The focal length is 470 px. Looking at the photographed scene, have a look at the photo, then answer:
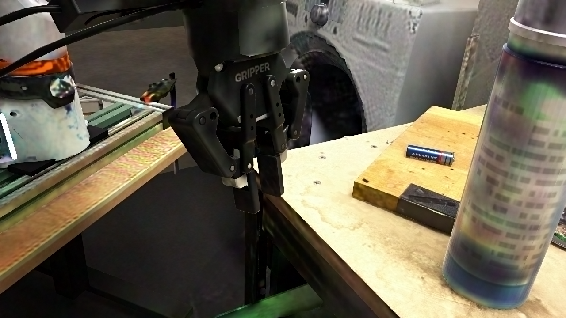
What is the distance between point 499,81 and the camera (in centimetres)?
30.5

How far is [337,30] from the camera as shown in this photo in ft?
4.21

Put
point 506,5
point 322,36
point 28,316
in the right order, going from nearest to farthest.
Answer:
1. point 506,5
2. point 322,36
3. point 28,316

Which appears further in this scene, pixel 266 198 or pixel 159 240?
pixel 159 240

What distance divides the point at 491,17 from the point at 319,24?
20.27 inches

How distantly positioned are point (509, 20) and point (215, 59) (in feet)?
2.61

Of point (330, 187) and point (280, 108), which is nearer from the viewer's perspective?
point (280, 108)

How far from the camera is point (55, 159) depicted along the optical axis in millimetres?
752

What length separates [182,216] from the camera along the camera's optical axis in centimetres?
195.0

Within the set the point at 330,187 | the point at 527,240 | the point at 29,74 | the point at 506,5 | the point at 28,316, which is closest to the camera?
the point at 527,240

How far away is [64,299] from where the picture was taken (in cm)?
152.6

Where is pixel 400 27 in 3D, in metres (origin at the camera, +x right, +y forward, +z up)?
(0.274, 1.099, 0.308)

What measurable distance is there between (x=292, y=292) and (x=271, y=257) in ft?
0.18

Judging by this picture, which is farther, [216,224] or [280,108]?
[216,224]

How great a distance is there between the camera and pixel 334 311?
1.453 feet

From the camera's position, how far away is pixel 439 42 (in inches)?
44.01

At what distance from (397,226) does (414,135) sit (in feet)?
0.55

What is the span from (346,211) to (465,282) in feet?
0.44

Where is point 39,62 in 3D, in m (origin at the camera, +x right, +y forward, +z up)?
(-0.357, 0.690, 0.142)

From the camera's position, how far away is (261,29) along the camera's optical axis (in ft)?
1.03

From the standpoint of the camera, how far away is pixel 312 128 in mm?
1807

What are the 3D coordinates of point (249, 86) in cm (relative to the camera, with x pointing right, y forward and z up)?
(-2.4, 34.0, 5.2)

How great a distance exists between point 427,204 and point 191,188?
70.21 inches
